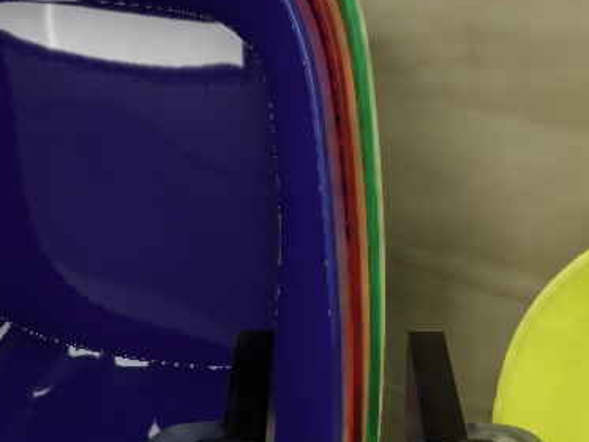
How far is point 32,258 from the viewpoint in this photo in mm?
304

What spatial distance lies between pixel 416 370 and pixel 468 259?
0.108 m

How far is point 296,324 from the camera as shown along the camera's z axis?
0.260 metres

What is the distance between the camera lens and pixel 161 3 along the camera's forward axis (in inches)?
10.06

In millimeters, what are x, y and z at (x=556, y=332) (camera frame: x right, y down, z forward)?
(51, 22, 199)

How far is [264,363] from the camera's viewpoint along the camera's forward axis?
0.173m

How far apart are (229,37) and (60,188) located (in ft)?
0.239

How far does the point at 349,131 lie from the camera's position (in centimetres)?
17.3

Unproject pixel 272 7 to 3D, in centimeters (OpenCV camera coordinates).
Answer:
(-0.5, -4.6, 21.6)

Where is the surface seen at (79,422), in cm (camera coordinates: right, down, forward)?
(-6.2, 5.8, 29.6)

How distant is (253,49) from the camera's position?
251mm

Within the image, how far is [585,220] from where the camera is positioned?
0.258m

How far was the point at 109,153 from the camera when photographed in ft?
0.917

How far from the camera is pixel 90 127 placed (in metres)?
0.279
